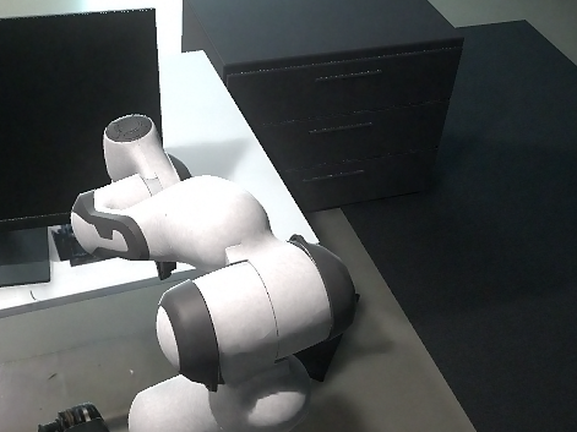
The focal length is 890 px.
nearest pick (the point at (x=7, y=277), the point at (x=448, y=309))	The point at (x=7, y=277).
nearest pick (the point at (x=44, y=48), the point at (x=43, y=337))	The point at (x=44, y=48).
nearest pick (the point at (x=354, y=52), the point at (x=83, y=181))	The point at (x=83, y=181).
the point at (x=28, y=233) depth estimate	1.93m.
